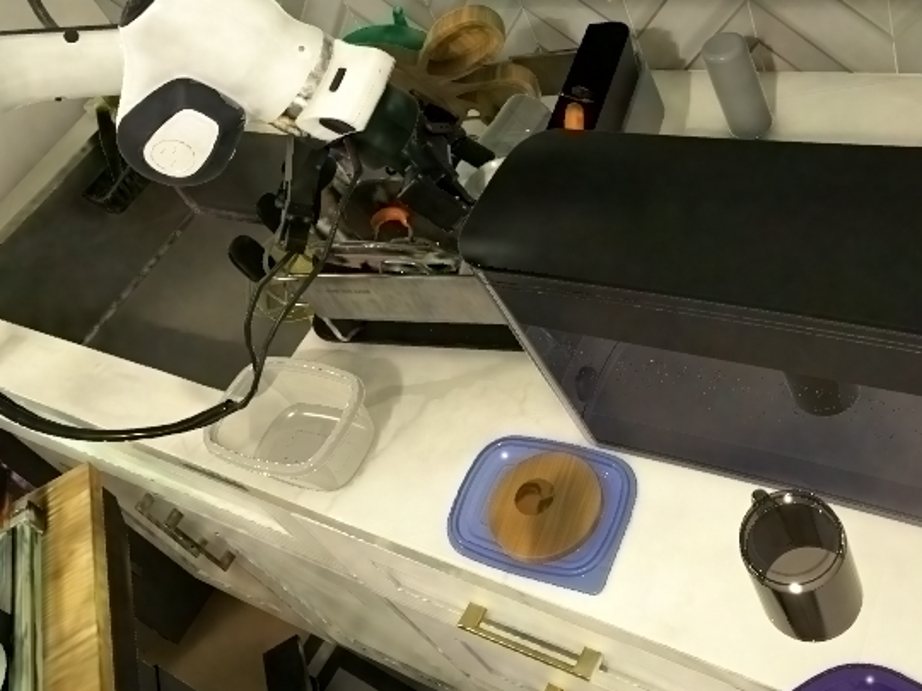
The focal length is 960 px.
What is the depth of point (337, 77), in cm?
74.5
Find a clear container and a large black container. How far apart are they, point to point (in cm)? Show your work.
Clear container: pixel (292, 442), depth: about 96.0 cm
Large black container: pixel (851, 423), depth: about 61.2 cm
Gap across the image: about 45.1 cm
Depth gap = 96.0 - 61.2 = 34.8 cm
Straight-line distance = sqrt(gap across the image^2 + depth gap^2) = sqrt(45.1^2 + 34.8^2) = 57.0 cm
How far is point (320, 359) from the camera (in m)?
1.031
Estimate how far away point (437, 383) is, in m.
0.949
